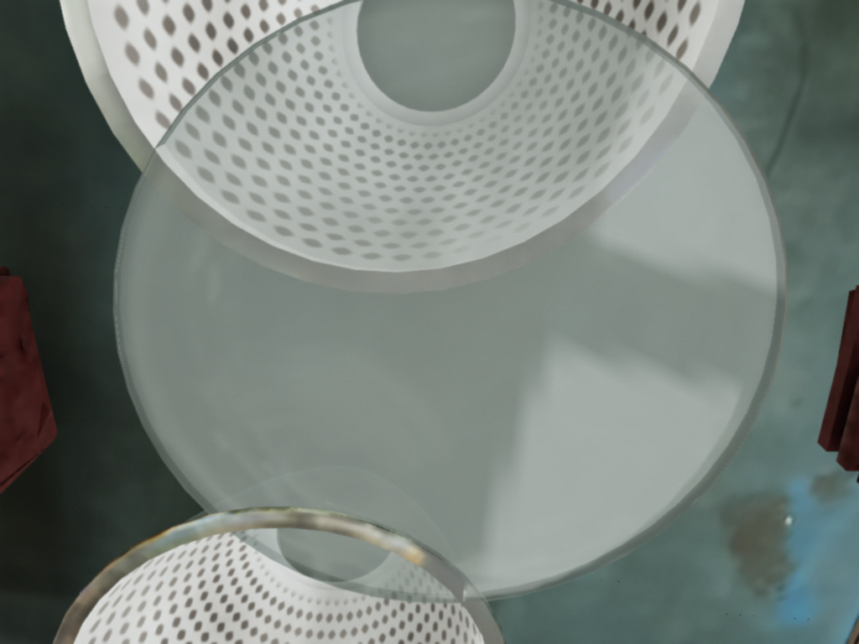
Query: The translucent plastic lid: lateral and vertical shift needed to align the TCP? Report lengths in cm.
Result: Right by 1.5 cm / up by 0.9 cm
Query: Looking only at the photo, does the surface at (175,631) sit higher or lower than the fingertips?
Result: Lower
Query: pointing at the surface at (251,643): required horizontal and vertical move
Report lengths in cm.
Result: Left by 4.0 cm / down by 8.6 cm
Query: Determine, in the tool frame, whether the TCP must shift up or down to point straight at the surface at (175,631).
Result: Down
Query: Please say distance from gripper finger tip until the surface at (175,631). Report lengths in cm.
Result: ~9.3 cm
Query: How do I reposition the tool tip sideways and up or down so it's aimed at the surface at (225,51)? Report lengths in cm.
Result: Left by 3.0 cm / up by 3.4 cm
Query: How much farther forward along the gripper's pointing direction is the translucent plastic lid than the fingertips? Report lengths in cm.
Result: ~0.8 cm
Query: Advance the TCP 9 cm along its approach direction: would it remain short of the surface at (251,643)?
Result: No
